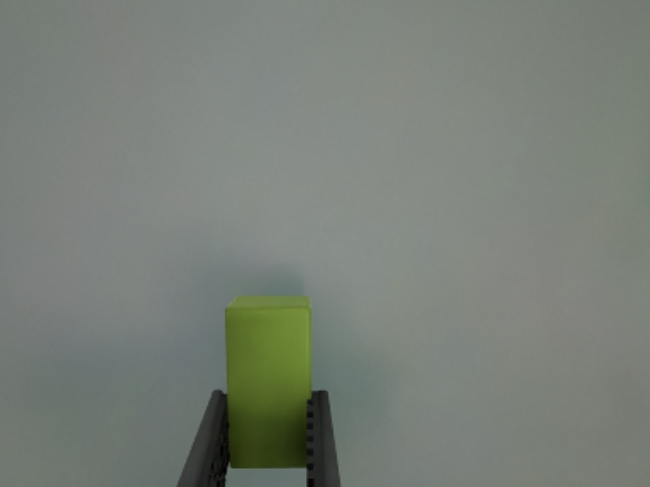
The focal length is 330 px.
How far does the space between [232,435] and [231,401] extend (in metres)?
0.012

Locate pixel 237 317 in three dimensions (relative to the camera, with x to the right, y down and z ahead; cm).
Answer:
(-2.9, 2.4, 10.6)

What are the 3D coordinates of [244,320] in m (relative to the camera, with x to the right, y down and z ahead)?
(-0.027, 0.025, 0.106)

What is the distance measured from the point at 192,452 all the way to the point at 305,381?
0.039 meters

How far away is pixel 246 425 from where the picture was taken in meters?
0.110

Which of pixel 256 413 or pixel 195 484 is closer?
pixel 195 484

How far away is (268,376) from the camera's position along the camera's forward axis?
0.357 feet

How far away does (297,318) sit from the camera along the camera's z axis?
0.107 m

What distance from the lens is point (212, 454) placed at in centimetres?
9.4

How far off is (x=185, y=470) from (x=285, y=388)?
36mm

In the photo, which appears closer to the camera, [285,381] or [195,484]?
[195,484]

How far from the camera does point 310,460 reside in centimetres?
9.3

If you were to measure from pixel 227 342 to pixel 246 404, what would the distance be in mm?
23

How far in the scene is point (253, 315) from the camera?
10.6 cm

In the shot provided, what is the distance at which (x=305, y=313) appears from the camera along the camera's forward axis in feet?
0.352

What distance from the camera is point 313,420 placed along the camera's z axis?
0.104 metres

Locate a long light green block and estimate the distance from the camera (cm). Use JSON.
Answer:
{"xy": [258, 394], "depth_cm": 10.9}
